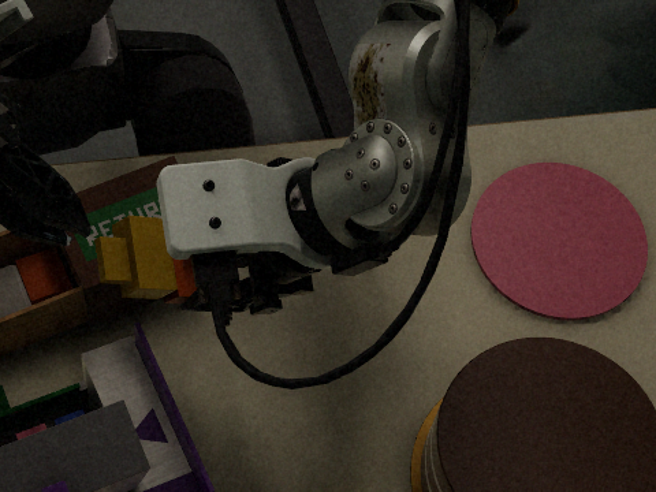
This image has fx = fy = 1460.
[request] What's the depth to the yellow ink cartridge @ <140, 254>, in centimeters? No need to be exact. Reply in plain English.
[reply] About 83 cm.
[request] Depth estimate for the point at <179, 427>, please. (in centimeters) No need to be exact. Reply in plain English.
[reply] The depth is 82 cm.
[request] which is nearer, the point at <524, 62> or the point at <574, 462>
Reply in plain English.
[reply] The nearer one is the point at <574, 462>.
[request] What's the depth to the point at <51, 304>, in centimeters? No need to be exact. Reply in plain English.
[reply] The depth is 91 cm.
